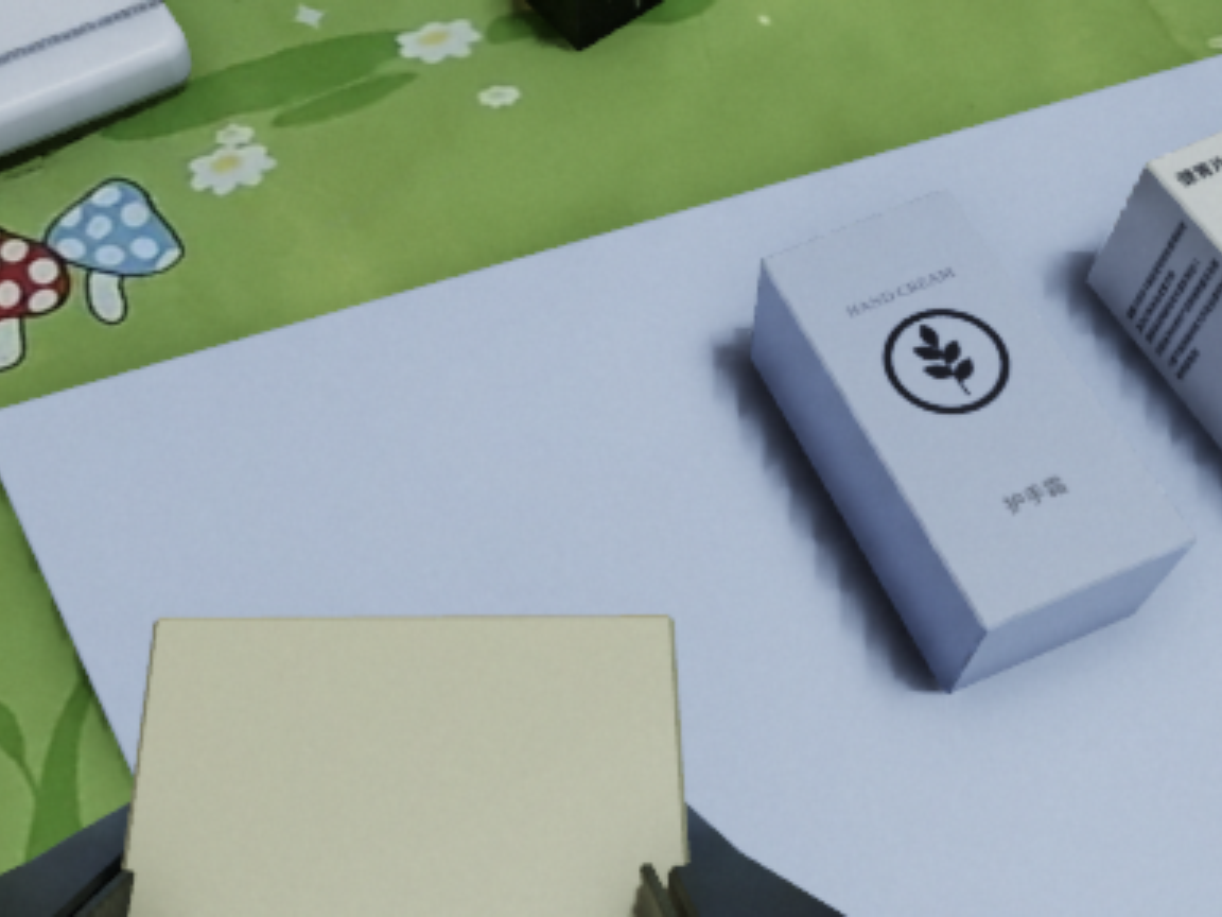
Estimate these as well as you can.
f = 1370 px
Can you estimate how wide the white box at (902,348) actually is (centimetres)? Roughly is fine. Roughly 5 centimetres.
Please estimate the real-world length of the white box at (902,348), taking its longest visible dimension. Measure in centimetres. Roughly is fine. Around 9 centimetres long.
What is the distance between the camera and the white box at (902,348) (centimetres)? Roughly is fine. Looks like 25 centimetres.
